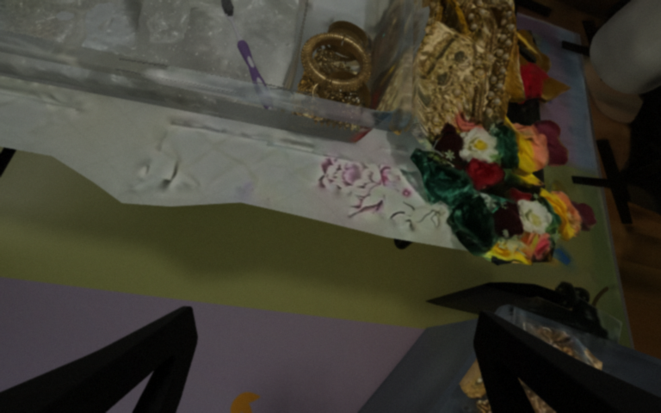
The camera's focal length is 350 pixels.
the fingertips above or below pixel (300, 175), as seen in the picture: Below
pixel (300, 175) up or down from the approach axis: Down
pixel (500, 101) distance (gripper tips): 423 millimetres
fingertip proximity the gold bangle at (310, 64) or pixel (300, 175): Pixel (300, 175)
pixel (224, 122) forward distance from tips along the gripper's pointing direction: 364 millimetres
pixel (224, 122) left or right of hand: Left
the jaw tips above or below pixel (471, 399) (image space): Above
